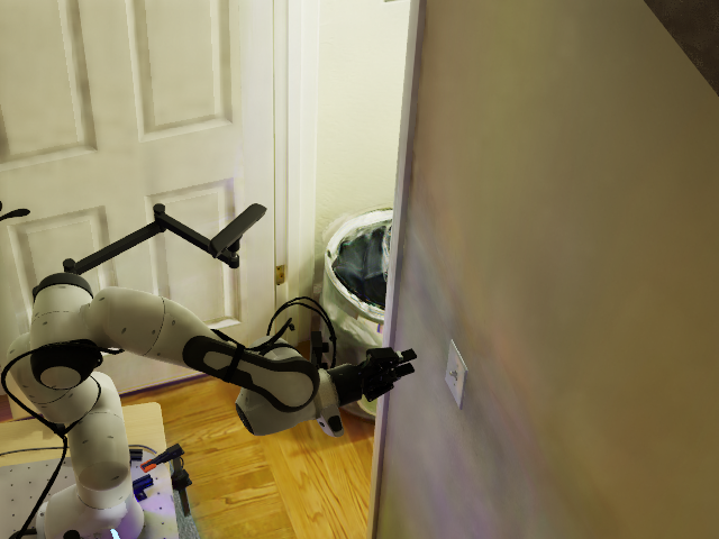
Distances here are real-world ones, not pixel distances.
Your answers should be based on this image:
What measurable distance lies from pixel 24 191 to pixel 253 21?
721 millimetres

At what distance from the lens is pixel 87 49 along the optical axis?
10.913 feet

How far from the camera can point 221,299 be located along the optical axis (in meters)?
4.140

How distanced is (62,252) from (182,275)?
0.373 m

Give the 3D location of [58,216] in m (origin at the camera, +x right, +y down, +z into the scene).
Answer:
(-0.773, -0.137, 3.692)

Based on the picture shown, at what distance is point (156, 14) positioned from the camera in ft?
10.892

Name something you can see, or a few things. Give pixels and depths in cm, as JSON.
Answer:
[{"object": "light switch", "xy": [460, 365], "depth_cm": 273.1}]

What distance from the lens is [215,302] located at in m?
4.141

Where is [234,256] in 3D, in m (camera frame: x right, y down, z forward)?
(-0.280, -0.029, 3.210)

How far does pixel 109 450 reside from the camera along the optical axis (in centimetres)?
267.5

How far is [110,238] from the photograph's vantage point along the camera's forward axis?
3804 mm

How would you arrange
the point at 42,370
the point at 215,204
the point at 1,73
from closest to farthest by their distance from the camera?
the point at 42,370, the point at 1,73, the point at 215,204

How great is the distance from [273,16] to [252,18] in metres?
0.057

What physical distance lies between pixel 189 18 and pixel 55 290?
1.073 m

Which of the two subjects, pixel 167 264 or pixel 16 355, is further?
pixel 167 264

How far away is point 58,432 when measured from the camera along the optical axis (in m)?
2.647

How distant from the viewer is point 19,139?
345.5 centimetres

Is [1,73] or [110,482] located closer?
[110,482]
